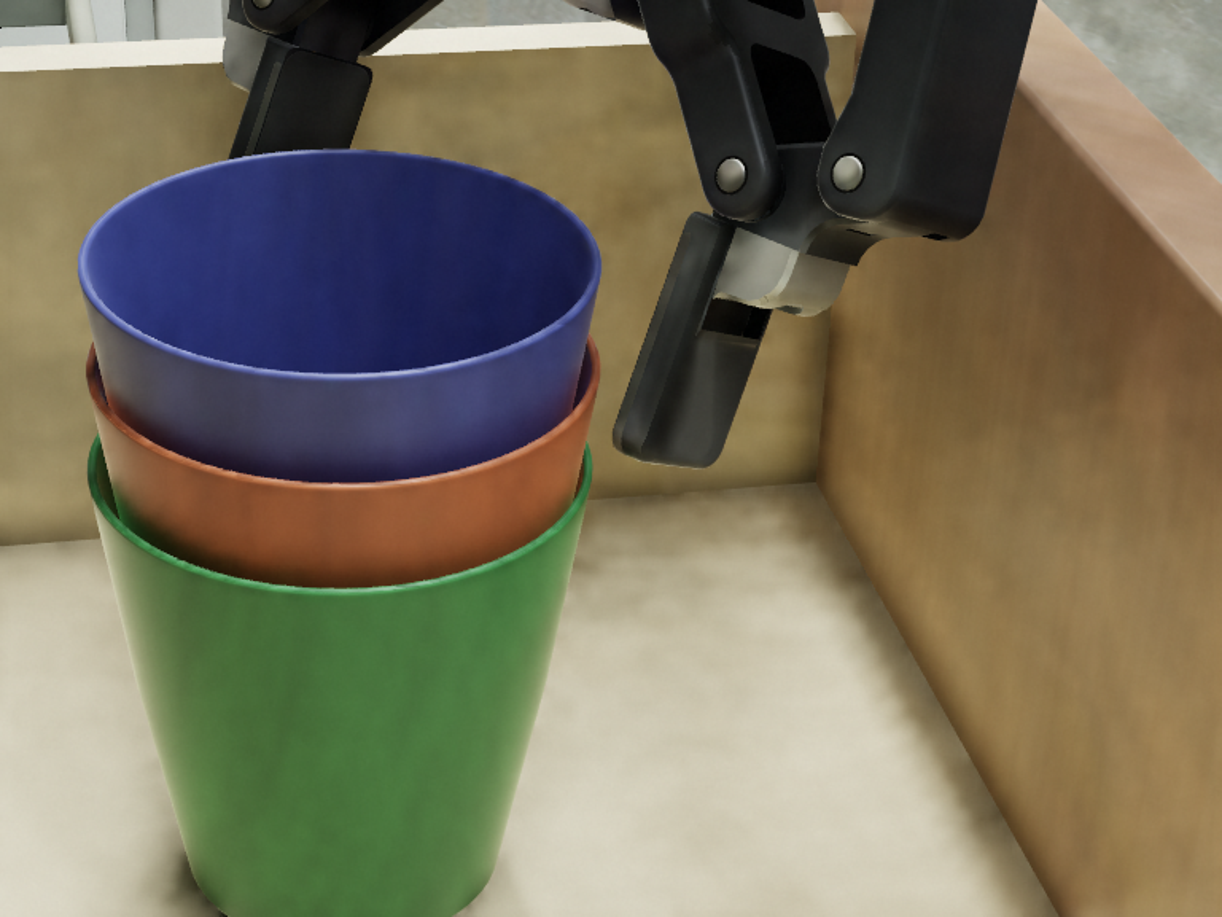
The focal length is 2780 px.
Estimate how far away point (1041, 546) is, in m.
0.458
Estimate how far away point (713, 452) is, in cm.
42.5
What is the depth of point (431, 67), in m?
0.518
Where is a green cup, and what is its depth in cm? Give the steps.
Pixel: (264, 720)
Endpoints: (133, 674), (546, 681)
Size in pixels = √((546 - 133)² + (681 - 674)²) = 413 px
True size ≈ 6.4 cm
Distance = focal length · true size / size in pixels = 2780 · 6.4 / 413 = 43.1 cm
